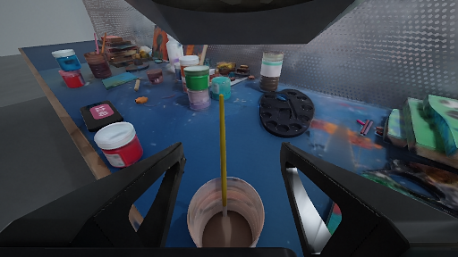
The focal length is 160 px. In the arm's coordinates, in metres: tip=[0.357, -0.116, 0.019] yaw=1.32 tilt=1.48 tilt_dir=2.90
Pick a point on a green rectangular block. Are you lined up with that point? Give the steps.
Green rectangular block: pixel (432, 144)
Where the gripper would land if it went straight down: (232, 224)
Offset right in the image ≈ 0.325 m
Offset up in the image ≈ 0.113 m
Image right, in the arm's axes = (cos(yaw), sin(yaw)) = (cos(1.32), sin(1.32)) = (0.248, 0.969)
Image up, in the arm's axes = (-sin(yaw), cos(yaw)) = (-0.969, 0.248)
Move = offset right · image right + offset up · image up = 0.325 · (0.248, 0.969) + 0.113 · (-0.969, 0.248) = (-0.029, 0.343) m
New position = tip + move = (0.357, -0.116) + (-0.029, 0.343) = (0.328, 0.227) m
Length of the move = √((-0.029)² + 0.343²) = 0.344 m
Lined up (within 0.02 m)? 0.344 ≥ 0.02, so no
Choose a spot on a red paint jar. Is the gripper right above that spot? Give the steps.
Red paint jar: pixel (129, 152)
Where the gripper would land if it went straight down: (232, 224)
Offset right in the image ≈ -0.173 m
Offset up in the image ≈ 0.112 m
Image right, in the arm's axes = (cos(yaw), sin(yaw)) = (cos(1.32), sin(1.32)) = (0.248, 0.969)
Image up, in the arm's axes = (-sin(yaw), cos(yaw)) = (-0.969, 0.248)
Move = offset right · image right + offset up · image up = -0.173 · (0.248, 0.969) + 0.112 · (-0.969, 0.248) = (-0.151, -0.140) m
New position = tip + move = (0.357, -0.116) + (-0.151, -0.140) = (0.206, -0.256) m
Length of the move = √((-0.151)² + (-0.140)²) = 0.206 m
Lined up (within 0.02 m)? 0.206 ≥ 0.02, so no
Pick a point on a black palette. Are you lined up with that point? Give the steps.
Black palette: pixel (293, 111)
Where the gripper would land if it went straight down: (232, 224)
Offset right in the image ≈ 0.164 m
Offset up in the image ≈ 0.283 m
Image right, in the arm's axes = (cos(yaw), sin(yaw)) = (cos(1.32), sin(1.32)) = (0.248, 0.969)
Image up, in the arm's axes = (-sin(yaw), cos(yaw)) = (-0.969, 0.248)
Move = offset right · image right + offset up · image up = 0.164 · (0.248, 0.969) + 0.283 · (-0.969, 0.248) = (-0.234, 0.229) m
New position = tip + move = (0.357, -0.116) + (-0.234, 0.229) = (0.123, 0.113) m
Length of the move = √((-0.234)² + 0.229²) = 0.327 m
Lined up (within 0.02 m)? 0.327 ≥ 0.02, so no
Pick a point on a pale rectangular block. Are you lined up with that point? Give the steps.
Pale rectangular block: pixel (396, 122)
Where the gripper would land if it went straight down: (232, 224)
Offset right in the image ≈ 0.359 m
Offset up in the image ≈ 0.209 m
Image right, in the arm's axes = (cos(yaw), sin(yaw)) = (cos(1.32), sin(1.32)) = (0.248, 0.969)
Image up, in the arm's axes = (-sin(yaw), cos(yaw)) = (-0.969, 0.248)
Move = offset right · image right + offset up · image up = 0.359 · (0.248, 0.969) + 0.209 · (-0.969, 0.248) = (-0.113, 0.400) m
New position = tip + move = (0.357, -0.116) + (-0.113, 0.400) = (0.244, 0.284) m
Length of the move = √((-0.113)² + 0.400²) = 0.416 m
Lined up (within 0.02 m)? 0.416 ≥ 0.02, so no
